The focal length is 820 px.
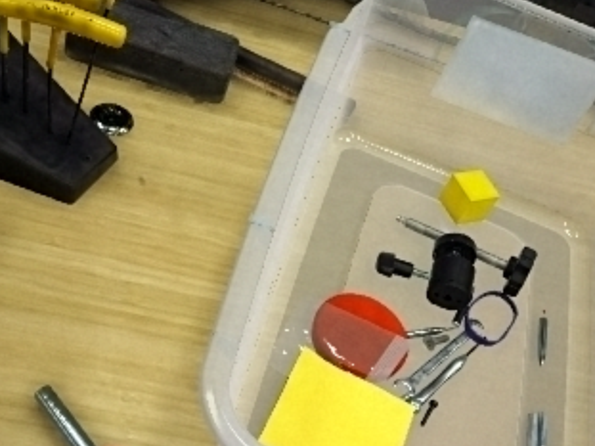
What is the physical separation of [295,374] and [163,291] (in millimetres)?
97

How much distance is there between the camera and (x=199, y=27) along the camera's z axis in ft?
2.06

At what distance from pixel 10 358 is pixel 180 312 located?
0.346ft

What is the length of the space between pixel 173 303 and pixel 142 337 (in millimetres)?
33

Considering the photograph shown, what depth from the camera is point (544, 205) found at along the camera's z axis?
670 mm

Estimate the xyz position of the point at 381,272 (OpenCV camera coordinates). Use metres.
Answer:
(0.055, 0.033, 0.548)

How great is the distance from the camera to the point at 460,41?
58.6cm

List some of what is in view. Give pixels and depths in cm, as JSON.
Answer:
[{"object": "small yellow block", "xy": [456, 196], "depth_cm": 61.2}]

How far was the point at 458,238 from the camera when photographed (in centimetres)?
56.9

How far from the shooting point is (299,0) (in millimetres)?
746

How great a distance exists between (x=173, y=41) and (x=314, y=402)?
0.958 ft

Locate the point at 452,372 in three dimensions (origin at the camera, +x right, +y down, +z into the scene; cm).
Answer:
(9.7, 9.4, 52.2)

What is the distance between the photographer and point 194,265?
1.716 feet

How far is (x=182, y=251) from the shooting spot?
527 mm

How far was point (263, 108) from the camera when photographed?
25.21 inches
